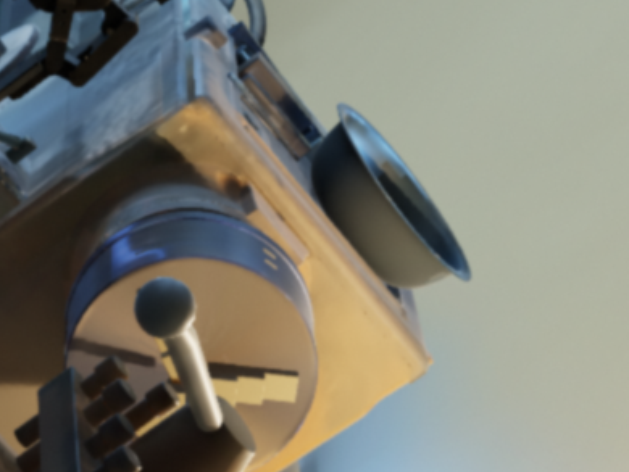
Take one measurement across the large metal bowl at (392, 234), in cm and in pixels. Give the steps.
True span ≈ 16.9 cm
Edges: (324, 137), (439, 281)
Span in the image = √((439 − 324)² + (281 − 137)²) = 184 px
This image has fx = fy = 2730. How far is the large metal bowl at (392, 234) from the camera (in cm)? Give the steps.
Depth = focal length × true span ÷ span in the image = 2730 × 16.9 ÷ 184 = 250.7 cm
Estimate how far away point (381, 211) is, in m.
2.454
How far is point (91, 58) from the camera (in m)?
1.781
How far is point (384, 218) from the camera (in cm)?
245.4
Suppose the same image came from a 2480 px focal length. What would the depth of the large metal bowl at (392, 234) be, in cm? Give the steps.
Depth = focal length × true span ÷ span in the image = 2480 × 16.9 ÷ 184 = 227.8 cm
